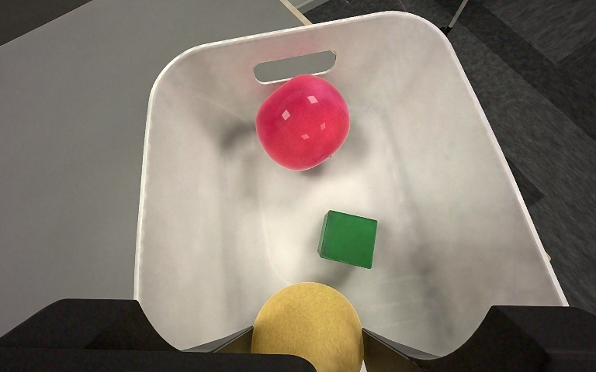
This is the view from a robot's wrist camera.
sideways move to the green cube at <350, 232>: right 3.5 cm
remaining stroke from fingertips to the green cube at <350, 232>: 4.2 cm
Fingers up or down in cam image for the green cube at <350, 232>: up
